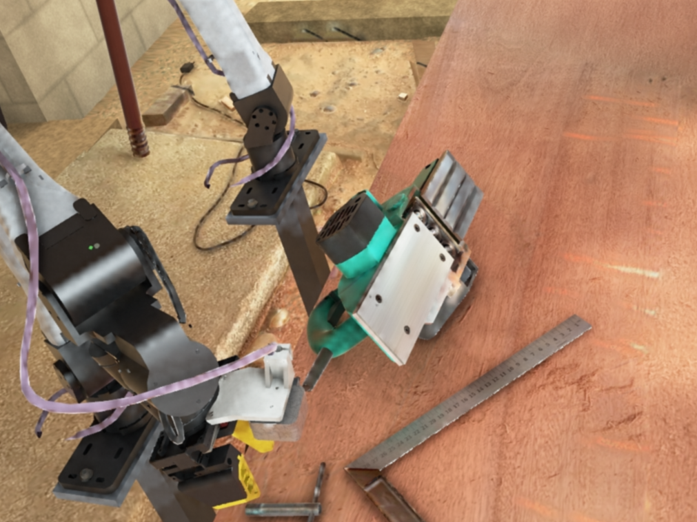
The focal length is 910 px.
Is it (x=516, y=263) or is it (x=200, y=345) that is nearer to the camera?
(x=200, y=345)

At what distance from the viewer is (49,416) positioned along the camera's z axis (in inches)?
75.58

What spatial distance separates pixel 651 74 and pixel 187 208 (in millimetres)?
1416

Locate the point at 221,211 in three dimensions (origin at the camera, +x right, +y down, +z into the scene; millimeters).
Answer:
(-333, -131, 2404)

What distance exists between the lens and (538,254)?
3.517 ft

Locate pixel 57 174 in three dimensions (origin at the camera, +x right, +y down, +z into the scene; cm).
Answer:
(-83.4, -24.8, 262.4)

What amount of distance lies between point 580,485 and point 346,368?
293 mm

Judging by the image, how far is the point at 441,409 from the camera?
3.014 ft

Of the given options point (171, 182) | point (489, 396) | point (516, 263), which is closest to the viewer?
point (489, 396)

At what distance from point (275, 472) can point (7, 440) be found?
1.165 meters

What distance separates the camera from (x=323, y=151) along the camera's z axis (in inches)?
103.81

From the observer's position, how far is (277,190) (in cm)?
128.0

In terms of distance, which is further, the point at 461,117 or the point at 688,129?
the point at 461,117

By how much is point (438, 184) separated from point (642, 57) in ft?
1.629

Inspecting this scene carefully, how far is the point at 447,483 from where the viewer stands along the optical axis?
85.4 centimetres

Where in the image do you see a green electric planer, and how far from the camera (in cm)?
(420, 270), 96.8 cm

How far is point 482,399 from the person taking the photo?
3.005 feet

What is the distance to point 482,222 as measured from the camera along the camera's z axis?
1144mm
